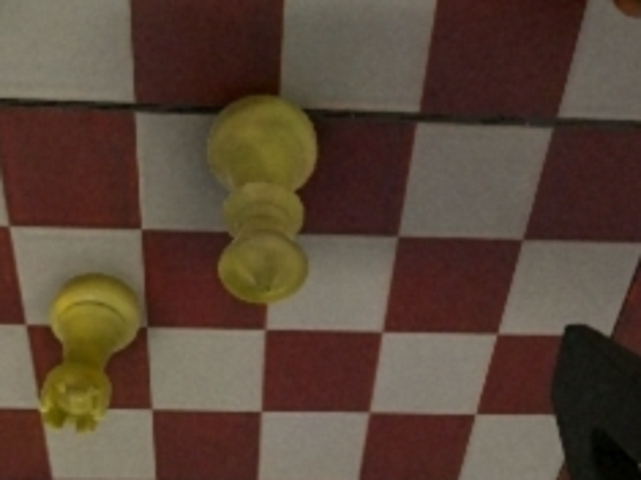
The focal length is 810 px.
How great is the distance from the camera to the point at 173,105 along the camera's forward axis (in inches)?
7.61

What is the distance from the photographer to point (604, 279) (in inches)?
9.25

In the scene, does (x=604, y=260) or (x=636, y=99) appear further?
(x=604, y=260)

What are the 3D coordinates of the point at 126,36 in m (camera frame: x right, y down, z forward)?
(-0.045, -0.047, 0.183)

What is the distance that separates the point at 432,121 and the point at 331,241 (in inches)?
1.72

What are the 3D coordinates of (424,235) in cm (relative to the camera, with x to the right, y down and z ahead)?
(2.8, -0.1, 22.1)

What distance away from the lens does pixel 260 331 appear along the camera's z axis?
0.782ft

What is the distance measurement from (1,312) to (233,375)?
70 millimetres

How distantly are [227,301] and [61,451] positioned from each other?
0.085 metres

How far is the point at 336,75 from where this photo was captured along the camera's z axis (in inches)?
7.54

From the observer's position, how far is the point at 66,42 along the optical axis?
0.182 m

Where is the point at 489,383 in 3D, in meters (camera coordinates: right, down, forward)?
(0.053, 0.045, 0.257)

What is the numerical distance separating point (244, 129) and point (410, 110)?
42 millimetres

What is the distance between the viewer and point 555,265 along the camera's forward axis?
0.757 ft

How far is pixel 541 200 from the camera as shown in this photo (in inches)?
8.54

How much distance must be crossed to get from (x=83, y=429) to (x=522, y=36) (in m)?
0.142

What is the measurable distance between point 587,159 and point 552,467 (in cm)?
12.4

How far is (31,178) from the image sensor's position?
0.664 feet

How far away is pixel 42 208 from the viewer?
0.683 feet
